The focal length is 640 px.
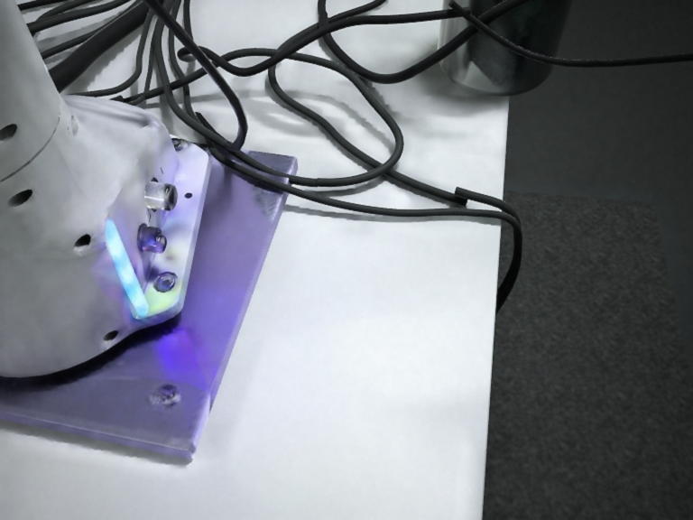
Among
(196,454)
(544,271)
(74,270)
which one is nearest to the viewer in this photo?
(74,270)

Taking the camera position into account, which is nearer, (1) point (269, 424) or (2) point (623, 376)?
(1) point (269, 424)

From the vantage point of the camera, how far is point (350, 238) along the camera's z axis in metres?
0.489

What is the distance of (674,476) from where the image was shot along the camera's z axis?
3.680ft

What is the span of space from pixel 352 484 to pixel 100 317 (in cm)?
18.2

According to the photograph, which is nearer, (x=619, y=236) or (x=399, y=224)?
(x=399, y=224)

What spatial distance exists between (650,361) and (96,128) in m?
1.191

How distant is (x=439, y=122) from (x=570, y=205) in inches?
41.44

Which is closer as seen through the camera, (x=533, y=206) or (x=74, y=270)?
(x=74, y=270)

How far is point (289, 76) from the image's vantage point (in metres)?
0.612

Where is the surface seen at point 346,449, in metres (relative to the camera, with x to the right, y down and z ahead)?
(0.000, 0.116, 0.390)

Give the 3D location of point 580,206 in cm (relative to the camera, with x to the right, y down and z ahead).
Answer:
(55.8, -12.8, 151.7)

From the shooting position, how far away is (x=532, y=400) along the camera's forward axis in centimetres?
121.5

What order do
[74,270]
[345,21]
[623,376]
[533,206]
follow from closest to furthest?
[74,270], [345,21], [623,376], [533,206]

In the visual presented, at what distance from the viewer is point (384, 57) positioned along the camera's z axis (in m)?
0.628

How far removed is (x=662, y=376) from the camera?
1240 mm

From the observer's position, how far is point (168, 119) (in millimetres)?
576

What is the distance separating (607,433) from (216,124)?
3.135ft

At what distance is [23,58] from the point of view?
29.1cm

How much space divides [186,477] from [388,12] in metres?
0.511

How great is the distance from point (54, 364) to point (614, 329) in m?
1.174

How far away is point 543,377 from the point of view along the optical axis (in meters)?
1.244

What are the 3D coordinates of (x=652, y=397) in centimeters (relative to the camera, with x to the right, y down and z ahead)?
(58.4, 26.2, 121.3)
